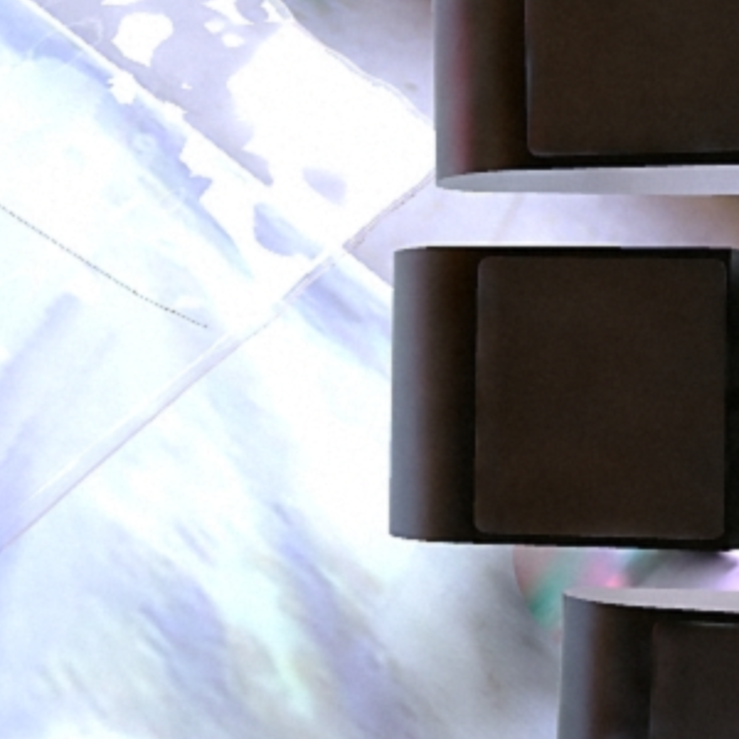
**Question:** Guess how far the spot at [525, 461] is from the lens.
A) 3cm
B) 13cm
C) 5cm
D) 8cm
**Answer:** B

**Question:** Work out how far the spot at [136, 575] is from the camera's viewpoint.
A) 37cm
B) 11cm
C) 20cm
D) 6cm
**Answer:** C

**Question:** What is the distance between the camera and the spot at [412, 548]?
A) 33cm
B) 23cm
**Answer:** B

